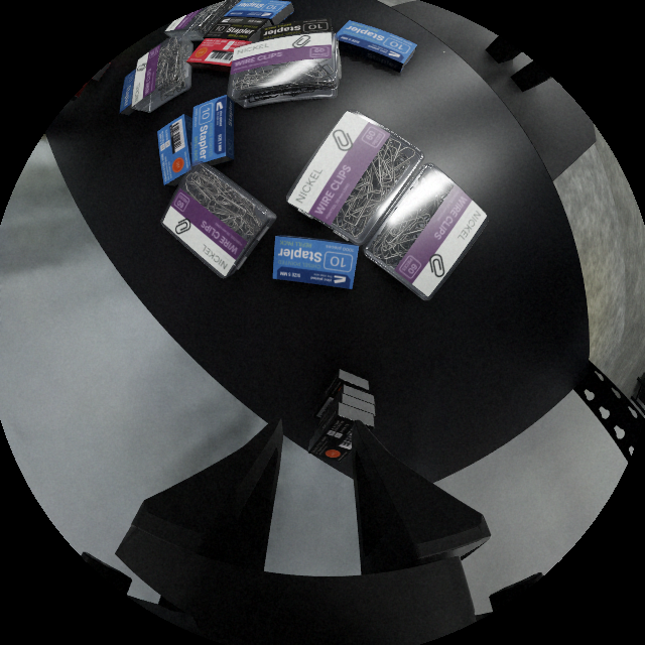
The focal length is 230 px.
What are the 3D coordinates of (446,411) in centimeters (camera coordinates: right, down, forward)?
(12.2, 8.8, 19.4)

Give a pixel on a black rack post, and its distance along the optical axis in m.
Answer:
[576, 387], 0.170 m

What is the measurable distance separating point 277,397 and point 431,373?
13.8 cm

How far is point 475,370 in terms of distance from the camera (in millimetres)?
172

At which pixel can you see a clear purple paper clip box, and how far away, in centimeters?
(423,207), 10.5 centimeters

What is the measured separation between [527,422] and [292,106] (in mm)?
406

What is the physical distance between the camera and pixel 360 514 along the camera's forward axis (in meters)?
0.07

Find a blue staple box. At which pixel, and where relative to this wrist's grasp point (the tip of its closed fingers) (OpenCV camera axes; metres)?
(294,261), offset (-0.014, -0.088, 0.034)

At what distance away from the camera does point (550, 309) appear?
0.14 metres

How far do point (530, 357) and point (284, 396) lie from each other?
0.799 feet

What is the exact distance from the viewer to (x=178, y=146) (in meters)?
0.11

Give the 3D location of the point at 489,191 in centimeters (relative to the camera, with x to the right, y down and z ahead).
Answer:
(11.5, -9.0, 11.3)

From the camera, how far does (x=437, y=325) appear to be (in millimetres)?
159

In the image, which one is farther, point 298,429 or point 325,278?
point 298,429

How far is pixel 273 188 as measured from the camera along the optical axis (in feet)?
0.43

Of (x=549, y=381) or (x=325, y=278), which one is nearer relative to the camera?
(x=325, y=278)

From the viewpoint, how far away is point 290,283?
6.20 inches

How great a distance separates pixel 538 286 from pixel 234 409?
306 millimetres

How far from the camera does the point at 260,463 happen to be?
0.07 m

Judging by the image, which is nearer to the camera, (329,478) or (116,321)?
(116,321)
